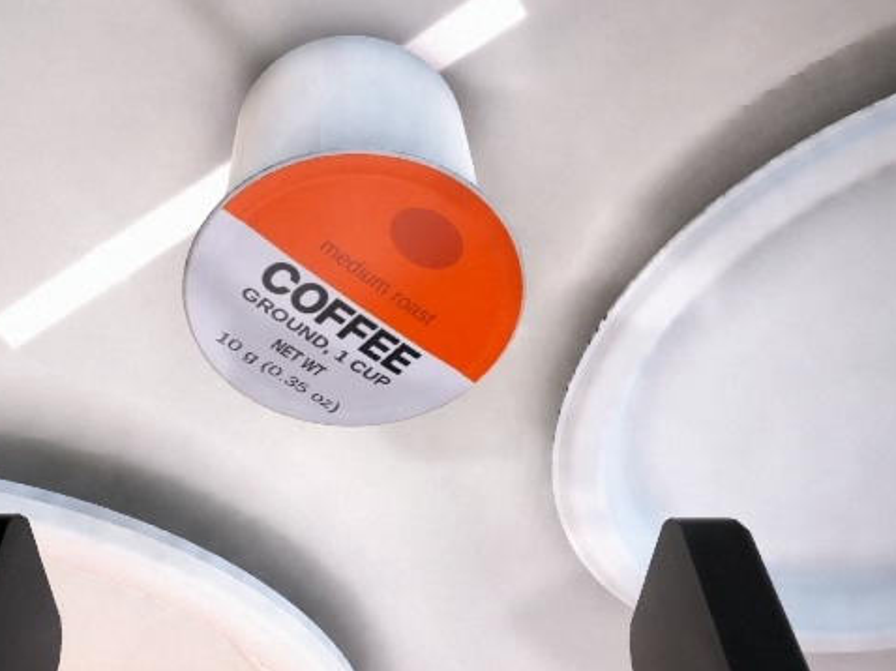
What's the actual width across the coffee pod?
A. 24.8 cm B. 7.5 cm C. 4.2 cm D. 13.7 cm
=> C
